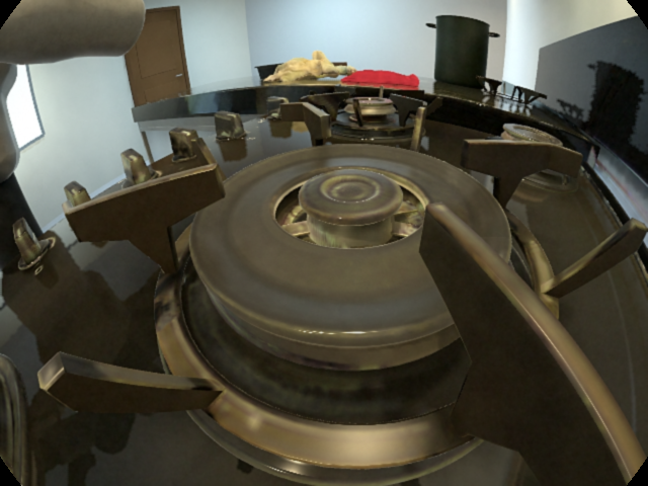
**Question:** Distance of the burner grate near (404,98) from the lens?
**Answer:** 26.3 cm

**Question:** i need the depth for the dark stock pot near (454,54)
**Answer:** 57.0 cm

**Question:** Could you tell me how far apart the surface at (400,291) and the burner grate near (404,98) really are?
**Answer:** 27.0 cm

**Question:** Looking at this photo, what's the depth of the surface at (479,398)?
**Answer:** 4.0 cm

